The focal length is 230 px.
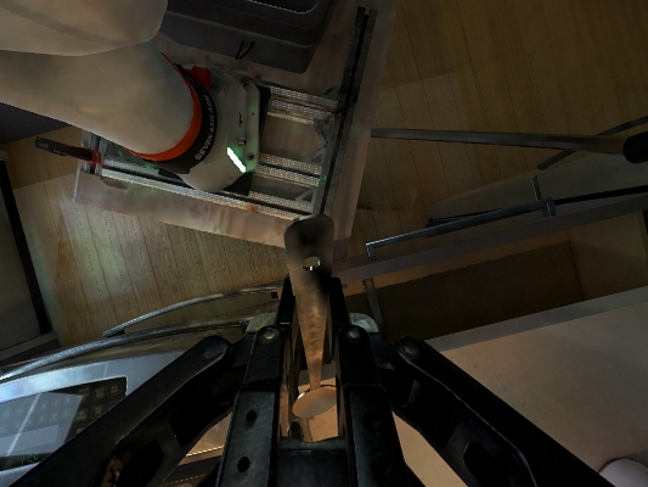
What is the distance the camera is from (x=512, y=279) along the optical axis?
1.753ft

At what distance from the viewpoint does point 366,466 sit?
0.047 metres

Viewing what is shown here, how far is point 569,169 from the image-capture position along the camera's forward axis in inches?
21.89

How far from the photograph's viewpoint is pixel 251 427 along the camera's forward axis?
0.169 ft

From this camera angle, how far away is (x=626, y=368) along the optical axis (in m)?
0.350

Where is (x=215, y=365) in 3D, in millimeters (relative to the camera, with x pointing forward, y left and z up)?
(70, 36, -39)

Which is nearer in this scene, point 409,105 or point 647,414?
point 647,414

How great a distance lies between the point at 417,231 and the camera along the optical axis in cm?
40.7

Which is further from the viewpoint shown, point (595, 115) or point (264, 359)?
point (595, 115)

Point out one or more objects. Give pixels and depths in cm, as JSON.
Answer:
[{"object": "steel utensil", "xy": [313, 401], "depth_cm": 26.7}]

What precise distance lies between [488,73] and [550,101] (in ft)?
1.172

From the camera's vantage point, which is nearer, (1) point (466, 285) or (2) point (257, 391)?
(2) point (257, 391)

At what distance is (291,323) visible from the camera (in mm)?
92

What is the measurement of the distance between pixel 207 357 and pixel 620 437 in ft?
1.938

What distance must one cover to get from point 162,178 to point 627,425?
866 mm

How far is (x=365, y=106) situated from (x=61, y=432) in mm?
744

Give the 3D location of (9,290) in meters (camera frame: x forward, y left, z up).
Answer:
(1.037, 1.603, -0.237)

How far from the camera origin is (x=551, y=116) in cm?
126.8
